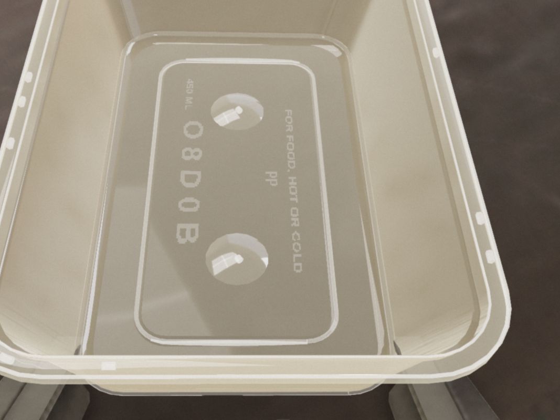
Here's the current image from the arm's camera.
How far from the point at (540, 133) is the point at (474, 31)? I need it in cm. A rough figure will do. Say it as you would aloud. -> five centimetres
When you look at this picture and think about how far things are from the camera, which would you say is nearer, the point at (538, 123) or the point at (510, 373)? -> the point at (510, 373)
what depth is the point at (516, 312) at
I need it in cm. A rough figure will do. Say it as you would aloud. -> twenty-three centimetres
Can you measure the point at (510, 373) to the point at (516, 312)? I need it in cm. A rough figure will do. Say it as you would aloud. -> two centimetres
